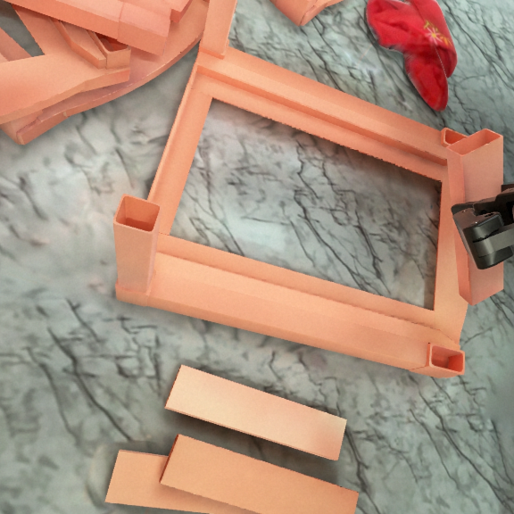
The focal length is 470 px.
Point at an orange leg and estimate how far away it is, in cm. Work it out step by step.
Pixel: (467, 174)
Endpoints: (447, 169), (503, 164)
Apparent size = √((503 − 447)² + (169 − 164)²) = 56 px
Actual size ≈ 4.0 cm
Depth = focal length × actual size ÷ apparent size = 470 × 4.0 ÷ 56 = 33.6 cm
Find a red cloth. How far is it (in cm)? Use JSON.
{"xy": [421, 35], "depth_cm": 61.8}
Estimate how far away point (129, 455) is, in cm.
36.1
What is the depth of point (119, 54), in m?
0.42
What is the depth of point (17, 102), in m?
0.38
